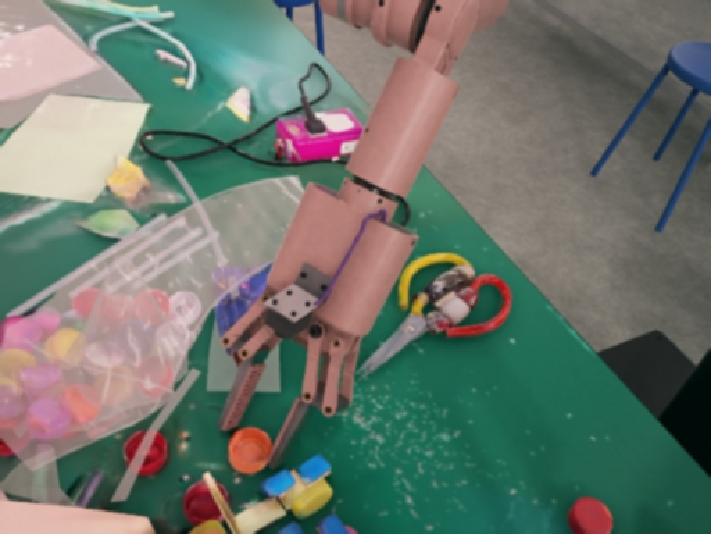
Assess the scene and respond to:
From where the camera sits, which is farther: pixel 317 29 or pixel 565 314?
pixel 317 29

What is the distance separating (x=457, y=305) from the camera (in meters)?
0.67

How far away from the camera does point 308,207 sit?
48.8 cm

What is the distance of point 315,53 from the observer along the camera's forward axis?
1.05 metres

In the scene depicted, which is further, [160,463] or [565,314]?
[565,314]

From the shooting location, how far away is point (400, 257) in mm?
475

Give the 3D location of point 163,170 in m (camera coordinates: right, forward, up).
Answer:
(-0.221, 0.795, 0.111)

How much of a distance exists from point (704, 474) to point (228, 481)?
400 millimetres

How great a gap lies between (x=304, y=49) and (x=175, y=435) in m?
0.69

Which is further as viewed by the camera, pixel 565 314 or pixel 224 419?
pixel 565 314

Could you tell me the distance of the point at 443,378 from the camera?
62.8 cm

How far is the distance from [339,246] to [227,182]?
0.35 meters

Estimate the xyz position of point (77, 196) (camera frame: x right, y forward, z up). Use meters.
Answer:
(-0.298, 0.740, 0.075)

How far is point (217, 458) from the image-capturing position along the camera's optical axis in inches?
21.30

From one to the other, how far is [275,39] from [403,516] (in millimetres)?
782

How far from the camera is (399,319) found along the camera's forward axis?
67.5cm

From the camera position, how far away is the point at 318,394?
496mm
